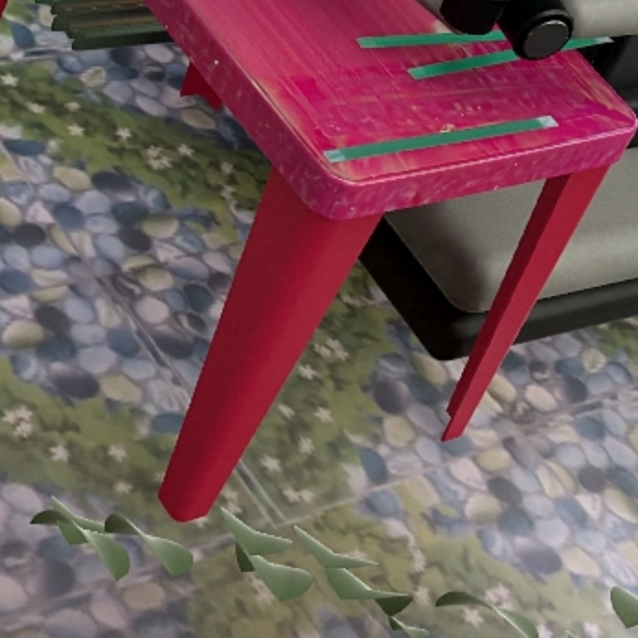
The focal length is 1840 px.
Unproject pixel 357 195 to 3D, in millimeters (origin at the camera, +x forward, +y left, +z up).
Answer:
(1692, -36, 113)

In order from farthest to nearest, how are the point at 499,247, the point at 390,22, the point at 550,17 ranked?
the point at 499,247 > the point at 390,22 > the point at 550,17

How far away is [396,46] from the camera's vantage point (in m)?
1.86

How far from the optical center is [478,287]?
7.092ft

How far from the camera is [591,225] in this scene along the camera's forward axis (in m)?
2.28

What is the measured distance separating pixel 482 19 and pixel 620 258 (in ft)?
2.05

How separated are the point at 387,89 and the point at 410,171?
12.1cm

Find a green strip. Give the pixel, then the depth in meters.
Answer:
[409, 142], 1.751 meters

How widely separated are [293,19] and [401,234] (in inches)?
18.50

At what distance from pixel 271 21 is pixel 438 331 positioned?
53.0 centimetres

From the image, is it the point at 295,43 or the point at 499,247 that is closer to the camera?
the point at 295,43

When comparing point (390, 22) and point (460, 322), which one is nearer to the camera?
point (390, 22)

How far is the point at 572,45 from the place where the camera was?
1980 millimetres

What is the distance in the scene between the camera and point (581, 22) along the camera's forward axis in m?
1.76

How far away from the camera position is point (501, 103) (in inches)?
73.05

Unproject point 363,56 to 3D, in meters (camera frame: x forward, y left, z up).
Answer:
(1.828, -0.044, 0.262)

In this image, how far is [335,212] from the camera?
1700 mm

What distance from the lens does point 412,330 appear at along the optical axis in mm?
2240
